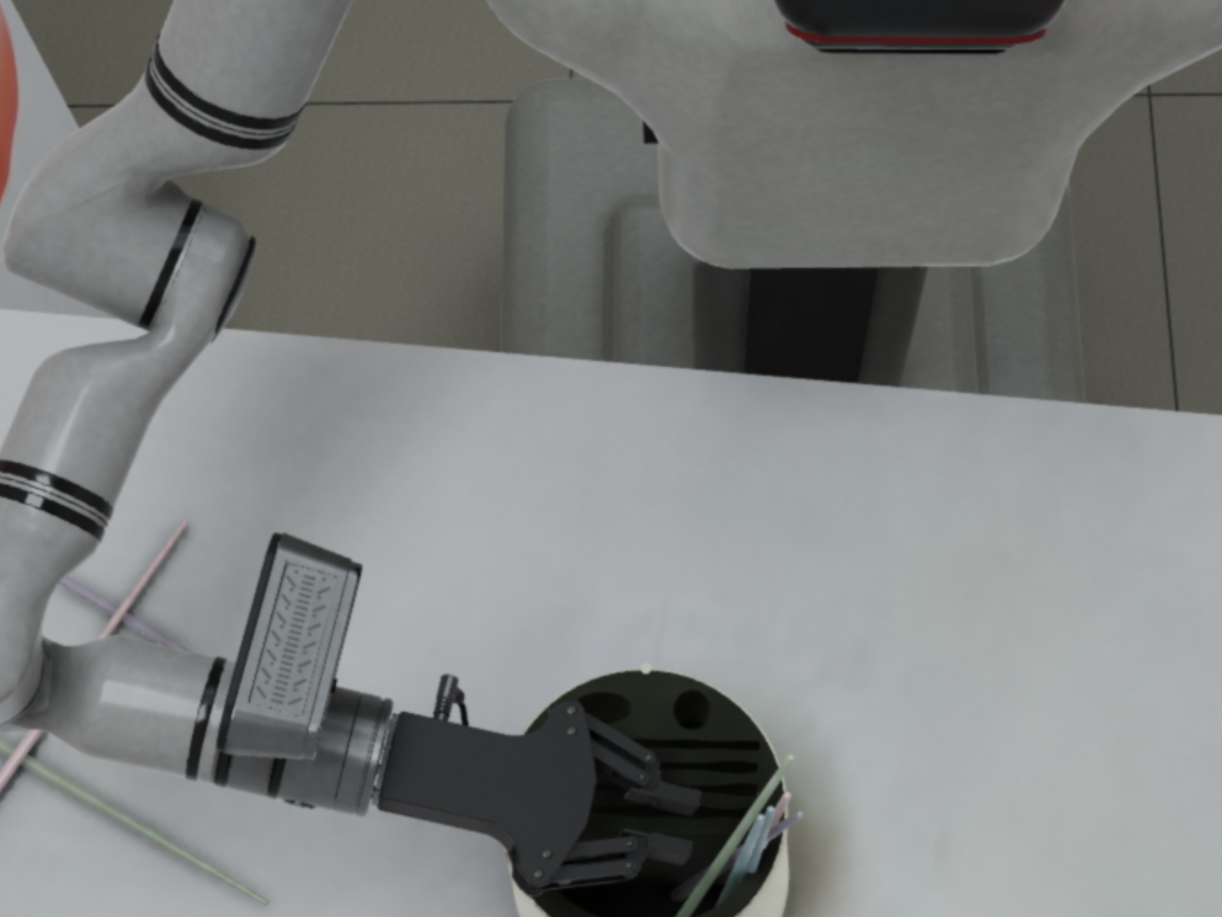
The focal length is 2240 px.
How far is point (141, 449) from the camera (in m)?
1.408
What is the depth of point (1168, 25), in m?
0.981
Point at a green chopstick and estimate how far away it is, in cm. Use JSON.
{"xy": [26, 763], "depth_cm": 133.2}
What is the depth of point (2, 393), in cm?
142.2
